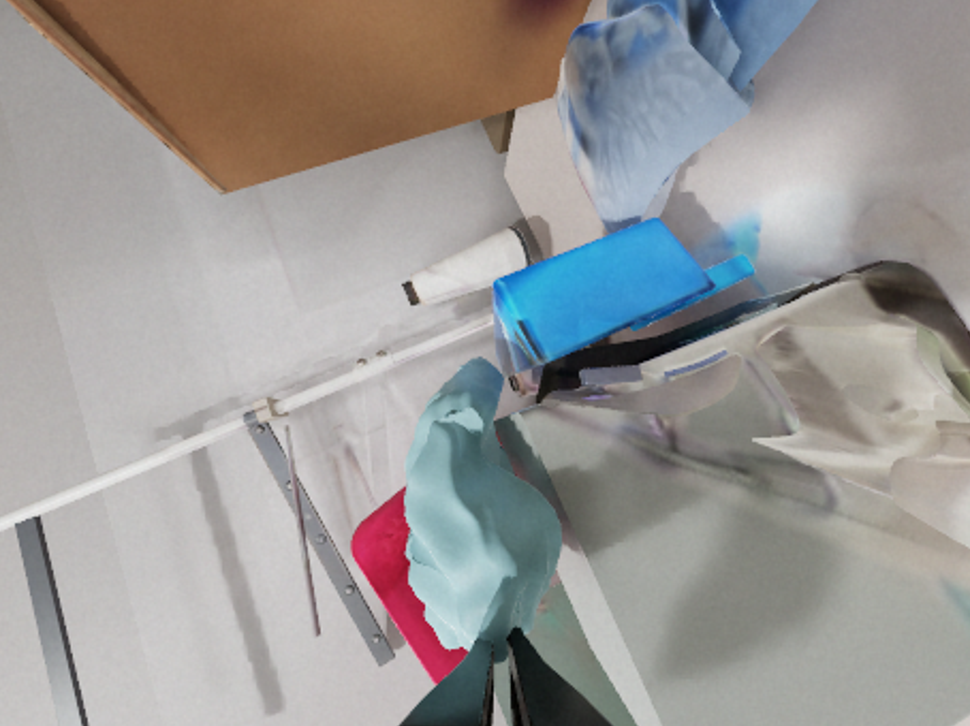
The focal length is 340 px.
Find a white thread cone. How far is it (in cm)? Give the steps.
Location: (483, 272)
Edges: (408, 300), (521, 245)
Apparent size = sqrt((521 - 408)**2 + (300 - 245)**2) = 126 px
True size ~ 17.8 cm
Depth = focal length * true size / apparent size = 340 * 17.8 / 126 = 48.0 cm
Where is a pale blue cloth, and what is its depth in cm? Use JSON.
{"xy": [509, 564], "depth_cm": 14.0}
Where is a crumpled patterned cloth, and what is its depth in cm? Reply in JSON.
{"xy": [686, 3], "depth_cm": 16.8}
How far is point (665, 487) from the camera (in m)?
0.178
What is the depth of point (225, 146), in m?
0.285
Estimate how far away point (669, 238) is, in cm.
23.2
